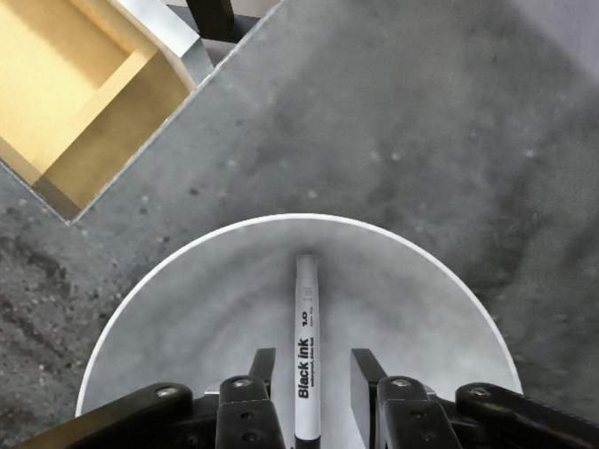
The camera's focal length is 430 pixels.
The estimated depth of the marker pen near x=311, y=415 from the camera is 0.200 metres.
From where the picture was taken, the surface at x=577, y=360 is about 0.234 metres away.
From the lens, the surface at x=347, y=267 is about 0.213 metres away.
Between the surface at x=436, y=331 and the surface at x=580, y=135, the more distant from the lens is the surface at x=580, y=135.
